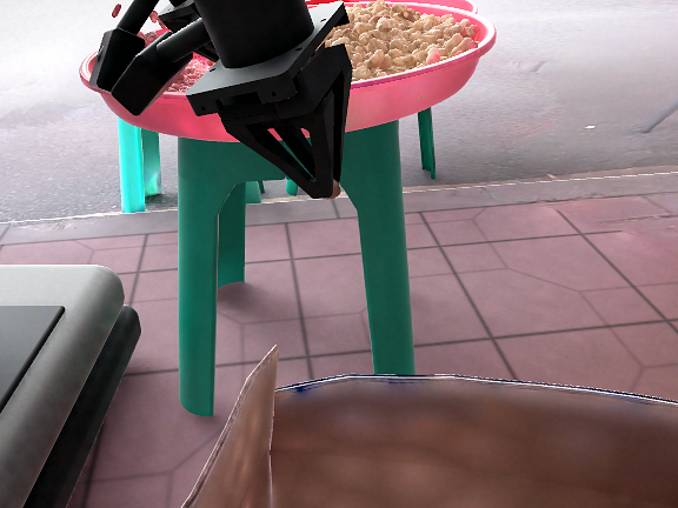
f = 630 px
**Question:** Is the surface at (18, 453) located more distant from the camera compared to the green stool at (221, 256)? Write 1 for yes and 0 for no.
**Answer:** 0

**Question:** Determine the distance from the green stool at (221, 256) to the surface at (18, 453).
**Answer:** 56.9cm

**Question:** How far apart are the surface at (421, 44) and the surface at (265, 421) in real space, point to point?
**Answer:** 44.9cm

**Question:** What is the distance between the camera and the surface at (2, 368)?
**Answer:** 70.6cm

